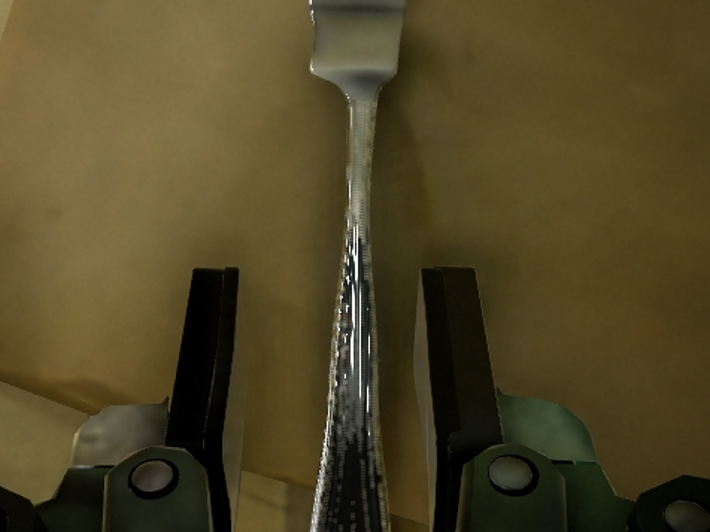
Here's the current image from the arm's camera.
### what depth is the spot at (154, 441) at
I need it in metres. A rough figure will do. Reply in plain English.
Roughly 0.13 m.

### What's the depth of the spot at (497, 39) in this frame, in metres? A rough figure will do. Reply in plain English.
0.19 m.

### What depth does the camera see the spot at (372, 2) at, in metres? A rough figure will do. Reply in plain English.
Estimated at 0.18 m.

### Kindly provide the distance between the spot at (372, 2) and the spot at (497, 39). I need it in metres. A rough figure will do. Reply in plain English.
~0.02 m

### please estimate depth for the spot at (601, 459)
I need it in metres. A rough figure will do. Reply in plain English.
I'd estimate 0.20 m.

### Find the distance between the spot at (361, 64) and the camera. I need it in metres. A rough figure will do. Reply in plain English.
About 0.18 m.

